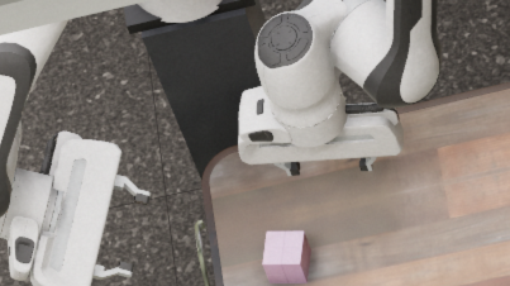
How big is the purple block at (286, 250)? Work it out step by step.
Actual size ~ 6.7 cm
Opposite edges: (286, 231), (286, 283)
Apparent size = 283 - 231 = 52 px
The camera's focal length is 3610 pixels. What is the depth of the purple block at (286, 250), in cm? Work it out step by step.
Distance from the camera = focal length * actual size / apparent size = 3610 * 6.7 / 52 = 465.1 cm
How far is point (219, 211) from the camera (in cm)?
473.1
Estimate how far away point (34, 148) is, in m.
5.698
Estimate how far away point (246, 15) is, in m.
4.706
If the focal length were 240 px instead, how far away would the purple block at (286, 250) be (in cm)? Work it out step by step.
Distance from the camera = focal length * actual size / apparent size = 240 * 6.7 / 52 = 30.9 cm
